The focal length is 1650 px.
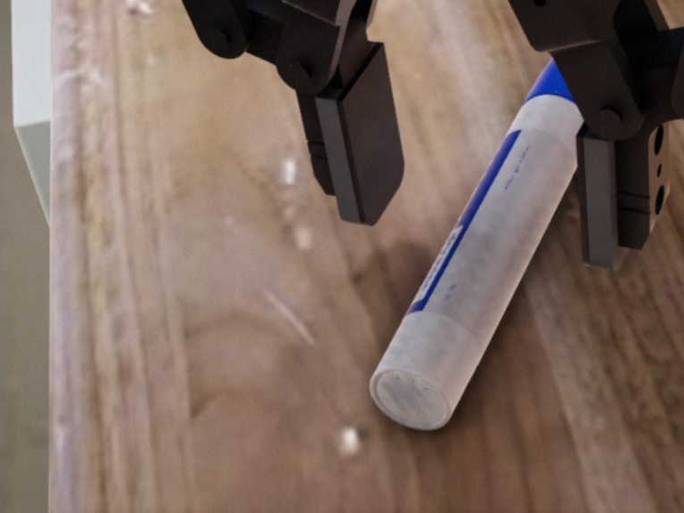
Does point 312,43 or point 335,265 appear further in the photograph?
point 335,265

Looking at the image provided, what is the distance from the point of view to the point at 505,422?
345 mm

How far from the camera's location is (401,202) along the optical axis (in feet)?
1.322

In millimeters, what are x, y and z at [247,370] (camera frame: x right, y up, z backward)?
(-21, -25, -368)

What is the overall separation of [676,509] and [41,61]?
123.2 cm

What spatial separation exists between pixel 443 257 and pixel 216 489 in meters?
0.070

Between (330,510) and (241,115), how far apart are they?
0.458ft

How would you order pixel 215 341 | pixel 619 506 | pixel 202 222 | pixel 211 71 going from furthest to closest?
pixel 211 71, pixel 202 222, pixel 215 341, pixel 619 506

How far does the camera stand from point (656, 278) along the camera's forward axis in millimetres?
370

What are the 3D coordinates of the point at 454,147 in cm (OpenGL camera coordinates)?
(2.8, 2.7, -41.6)

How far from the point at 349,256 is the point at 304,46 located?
0.066 meters

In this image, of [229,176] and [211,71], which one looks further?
[211,71]

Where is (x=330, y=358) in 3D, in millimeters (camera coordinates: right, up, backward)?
(-2, -23, -367)

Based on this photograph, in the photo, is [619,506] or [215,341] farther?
[215,341]

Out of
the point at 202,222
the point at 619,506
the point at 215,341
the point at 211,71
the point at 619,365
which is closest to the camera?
the point at 619,506

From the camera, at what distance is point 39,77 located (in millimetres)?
1468

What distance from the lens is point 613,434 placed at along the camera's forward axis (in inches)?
13.33

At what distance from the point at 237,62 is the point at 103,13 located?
53 millimetres

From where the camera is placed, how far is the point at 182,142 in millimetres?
434

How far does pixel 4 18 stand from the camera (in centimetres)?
215.8

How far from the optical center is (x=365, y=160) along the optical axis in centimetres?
36.5

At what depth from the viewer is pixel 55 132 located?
1.464 ft

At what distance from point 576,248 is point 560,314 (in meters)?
0.022
